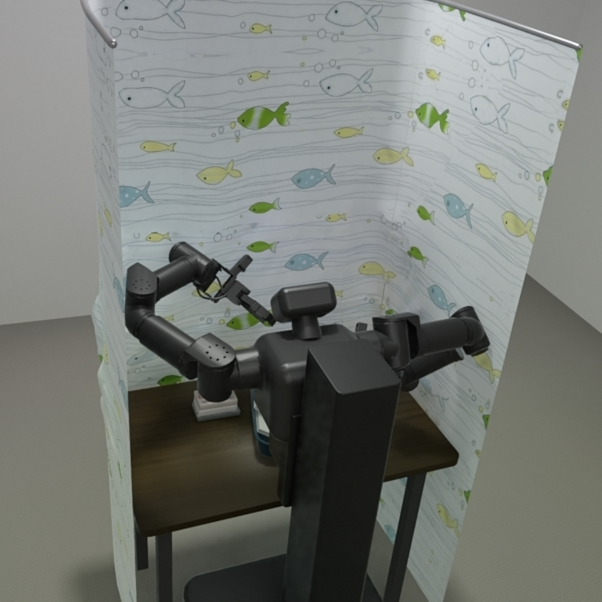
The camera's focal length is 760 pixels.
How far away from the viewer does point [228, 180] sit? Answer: 7.2 ft
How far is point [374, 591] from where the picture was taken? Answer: 7.8 ft
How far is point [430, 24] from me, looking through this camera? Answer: 7.1 ft
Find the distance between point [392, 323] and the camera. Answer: 6.3 ft
